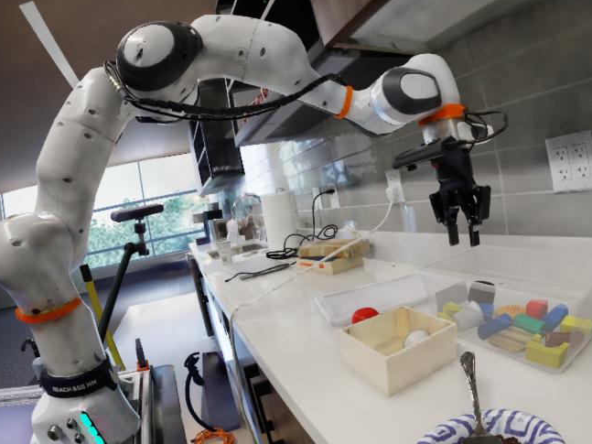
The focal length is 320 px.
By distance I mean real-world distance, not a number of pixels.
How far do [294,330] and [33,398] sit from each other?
696 mm

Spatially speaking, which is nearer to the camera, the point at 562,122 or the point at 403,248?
the point at 562,122

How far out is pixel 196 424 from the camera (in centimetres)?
150.3

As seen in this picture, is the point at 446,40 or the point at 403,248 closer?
the point at 446,40

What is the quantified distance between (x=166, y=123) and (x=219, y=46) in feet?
0.537

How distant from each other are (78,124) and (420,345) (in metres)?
0.556

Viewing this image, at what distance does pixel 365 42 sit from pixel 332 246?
711 millimetres

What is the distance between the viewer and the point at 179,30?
0.346 meters

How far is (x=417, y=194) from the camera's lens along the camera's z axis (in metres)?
0.948

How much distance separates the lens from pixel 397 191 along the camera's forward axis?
3.366 feet

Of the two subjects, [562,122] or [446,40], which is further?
[446,40]

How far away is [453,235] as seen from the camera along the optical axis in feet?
1.807

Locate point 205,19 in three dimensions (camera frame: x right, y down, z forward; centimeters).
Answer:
(-13.4, -30.8, 40.2)

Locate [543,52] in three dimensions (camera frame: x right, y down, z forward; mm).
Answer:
(523, -352, 457)

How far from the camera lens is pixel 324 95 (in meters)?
0.549

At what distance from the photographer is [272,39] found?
41.2 cm

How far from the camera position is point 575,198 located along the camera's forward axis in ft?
1.565

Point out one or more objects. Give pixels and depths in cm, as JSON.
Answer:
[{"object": "white power cable", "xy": [392, 192], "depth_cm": 101.8}, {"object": "clear plastic container", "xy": [529, 319], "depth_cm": 32.3}, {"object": "paper towel roll", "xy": [280, 208], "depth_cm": 181.4}, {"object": "cream wooden crate", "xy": [392, 376], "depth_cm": 36.8}]
